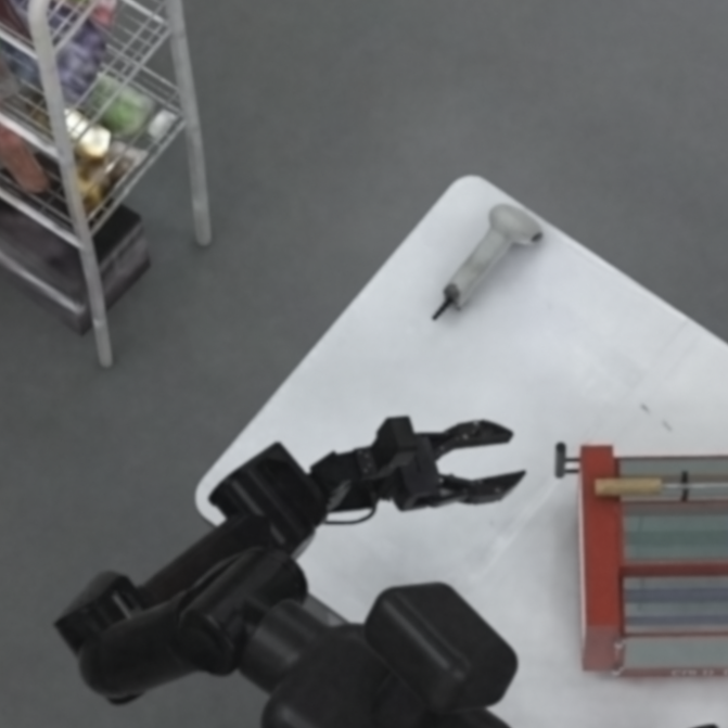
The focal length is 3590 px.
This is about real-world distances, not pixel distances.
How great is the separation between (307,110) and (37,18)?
116.8 cm

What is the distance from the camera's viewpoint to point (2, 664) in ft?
17.54

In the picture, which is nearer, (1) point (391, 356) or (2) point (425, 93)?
(1) point (391, 356)

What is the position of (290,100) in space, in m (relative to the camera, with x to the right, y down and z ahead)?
(-0.117, -0.420, 5.705)

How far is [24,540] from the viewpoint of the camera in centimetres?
542.3

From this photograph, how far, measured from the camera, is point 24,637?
5.36 m

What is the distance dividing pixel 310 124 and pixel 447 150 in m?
0.22

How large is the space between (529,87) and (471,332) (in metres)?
1.07

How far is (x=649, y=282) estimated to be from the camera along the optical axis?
5562 mm

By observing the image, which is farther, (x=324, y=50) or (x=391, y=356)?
(x=324, y=50)

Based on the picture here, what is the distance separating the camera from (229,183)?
565.0cm

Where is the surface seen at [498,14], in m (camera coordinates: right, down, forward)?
(0.216, -0.561, 5.755)

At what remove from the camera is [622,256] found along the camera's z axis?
5.58 m

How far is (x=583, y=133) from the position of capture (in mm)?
5667

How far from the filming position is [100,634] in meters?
4.11

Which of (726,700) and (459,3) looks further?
(459,3)

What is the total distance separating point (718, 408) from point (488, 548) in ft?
1.17

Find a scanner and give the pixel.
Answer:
(513, 230)
